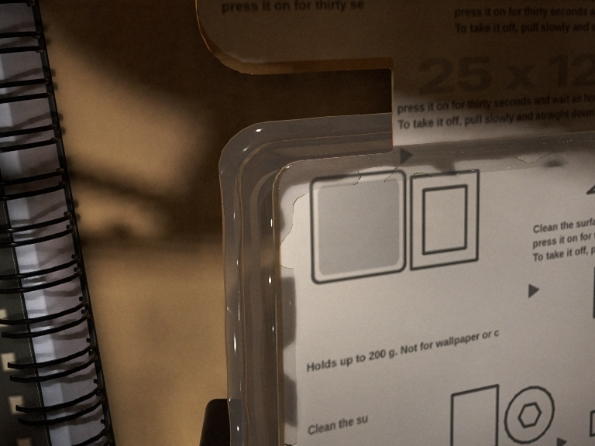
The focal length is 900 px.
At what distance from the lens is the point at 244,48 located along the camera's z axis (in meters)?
0.116

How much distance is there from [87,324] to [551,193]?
0.303ft

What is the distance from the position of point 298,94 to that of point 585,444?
8.0 cm

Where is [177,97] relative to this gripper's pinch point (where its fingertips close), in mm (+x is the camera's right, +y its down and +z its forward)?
(-51, -62, 1)

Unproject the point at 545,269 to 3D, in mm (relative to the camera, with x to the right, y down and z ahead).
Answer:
(39, 7, 143)

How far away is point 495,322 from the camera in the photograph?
5.54 inches

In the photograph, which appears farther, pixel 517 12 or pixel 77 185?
pixel 77 185

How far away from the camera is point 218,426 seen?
14.5cm

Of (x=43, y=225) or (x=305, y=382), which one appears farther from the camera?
(x=43, y=225)

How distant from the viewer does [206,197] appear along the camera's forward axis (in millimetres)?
174

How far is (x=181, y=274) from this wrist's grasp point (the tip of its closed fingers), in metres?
0.058

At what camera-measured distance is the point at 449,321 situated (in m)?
0.137

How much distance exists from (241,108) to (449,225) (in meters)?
0.054

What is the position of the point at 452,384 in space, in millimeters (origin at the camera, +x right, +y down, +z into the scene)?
(24, 25, 139)

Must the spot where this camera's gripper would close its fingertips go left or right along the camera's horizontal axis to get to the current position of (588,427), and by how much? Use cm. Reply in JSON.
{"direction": "right", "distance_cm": 2.1}

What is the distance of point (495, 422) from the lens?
14.4cm

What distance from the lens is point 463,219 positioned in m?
0.135

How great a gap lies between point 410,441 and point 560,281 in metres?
0.035

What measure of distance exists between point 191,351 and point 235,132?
4.4 cm

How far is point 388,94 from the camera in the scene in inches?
6.65

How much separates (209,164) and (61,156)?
29 mm

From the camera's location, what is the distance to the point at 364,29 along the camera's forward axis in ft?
0.402

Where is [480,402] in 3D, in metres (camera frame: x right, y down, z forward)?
(0.029, 0.028, 0.142)

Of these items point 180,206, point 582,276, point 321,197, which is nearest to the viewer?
point 321,197

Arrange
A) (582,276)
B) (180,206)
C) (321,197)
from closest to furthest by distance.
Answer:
(321,197), (582,276), (180,206)

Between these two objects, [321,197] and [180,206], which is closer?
[321,197]
